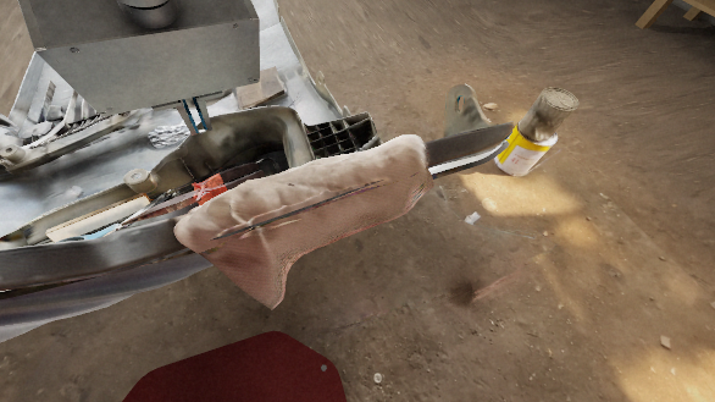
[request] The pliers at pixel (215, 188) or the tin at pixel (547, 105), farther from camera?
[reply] tin
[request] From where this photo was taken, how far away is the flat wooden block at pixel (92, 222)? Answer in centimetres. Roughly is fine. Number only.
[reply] 39
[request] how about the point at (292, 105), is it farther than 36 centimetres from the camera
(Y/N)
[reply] Y.
